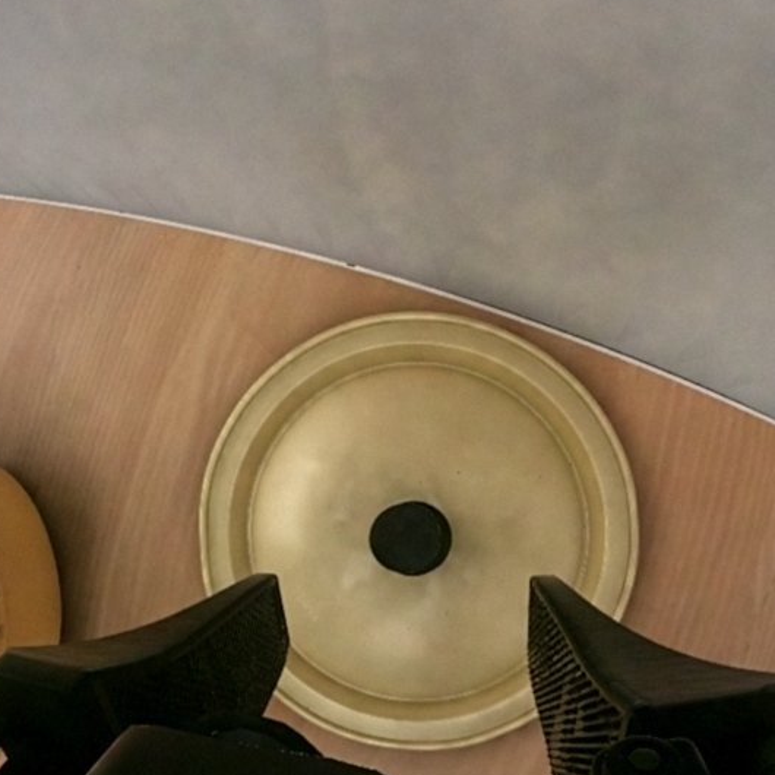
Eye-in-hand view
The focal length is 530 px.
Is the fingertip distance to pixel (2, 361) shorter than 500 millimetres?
Yep.
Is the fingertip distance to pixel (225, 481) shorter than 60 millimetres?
Nope.
